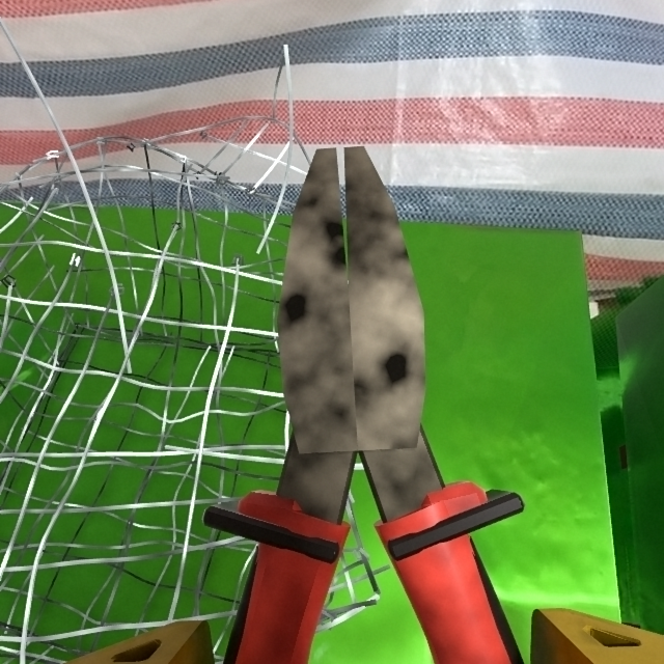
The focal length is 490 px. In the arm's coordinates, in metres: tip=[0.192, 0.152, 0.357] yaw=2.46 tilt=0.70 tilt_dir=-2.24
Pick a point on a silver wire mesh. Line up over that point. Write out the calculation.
Silver wire mesh: pixel (211, 545)
Where the gripper would land: (370, 593)
Gap right in the image ≈ -0.070 m
Gap up in the image ≈ 0.026 m
Image right, in the arm's axes = (cos(yaw), sin(yaw)) = (cos(2.46), sin(2.46)) = (-0.777, 0.630)
Image up, in the arm's axes = (-sin(yaw), cos(yaw)) = (-0.630, -0.777)
Move = gap right · image right + gap up · image up = -0.070 · (-0.777, 0.630) + 0.026 · (-0.630, -0.777) = (0.038, -0.064) m
New position = tip + move = (0.192, 0.152) + (0.038, -0.064) = (0.230, 0.088) m
Length of the move = √(0.038² + (-0.064)²) = 0.074 m
Lined up before the move (within 0.02 m)? 0.074 ≥ 0.02, so no
